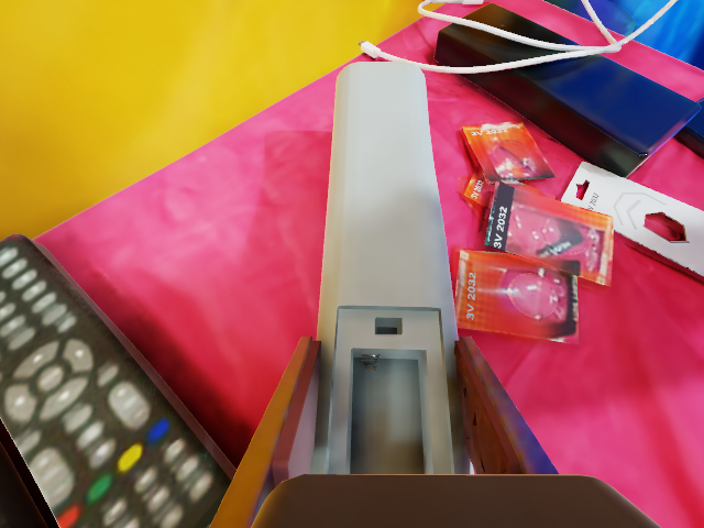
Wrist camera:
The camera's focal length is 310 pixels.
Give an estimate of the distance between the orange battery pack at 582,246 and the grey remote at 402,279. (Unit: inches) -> 5
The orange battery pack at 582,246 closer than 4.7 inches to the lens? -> No.
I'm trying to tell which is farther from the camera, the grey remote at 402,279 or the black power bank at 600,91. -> black power bank
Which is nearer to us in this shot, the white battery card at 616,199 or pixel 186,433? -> pixel 186,433
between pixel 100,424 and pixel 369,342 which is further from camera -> pixel 100,424
